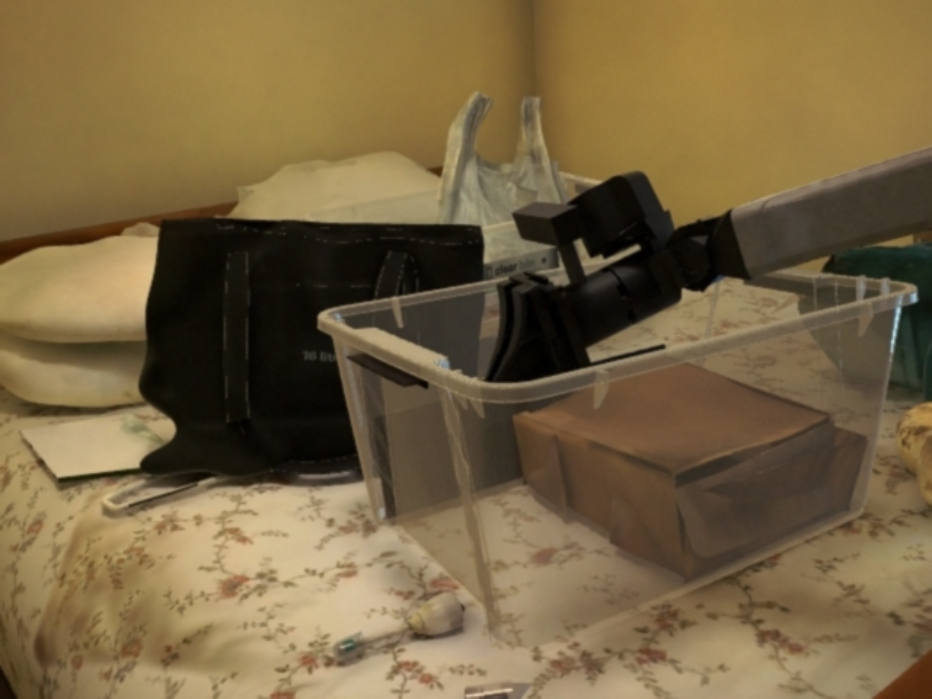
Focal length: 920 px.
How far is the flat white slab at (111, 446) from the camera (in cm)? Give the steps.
Physical size ≈ 17.3 cm
Edges: (37, 457), (163, 439)
Size in pixels = √((163 - 37)² + (457 - 439)²) = 127 px
Depth = focal length × physical size / size in pixels = 920 × 17.3 / 127 = 125.3 cm
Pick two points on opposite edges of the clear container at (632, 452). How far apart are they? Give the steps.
Physical size ≈ 55.7 cm
Edges: (367, 493), (883, 402)
Size in pixels = √((883 - 367)² + (493 - 402)²) = 524 px
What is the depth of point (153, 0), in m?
2.060
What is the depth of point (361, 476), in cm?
121.5
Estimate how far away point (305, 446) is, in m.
1.214
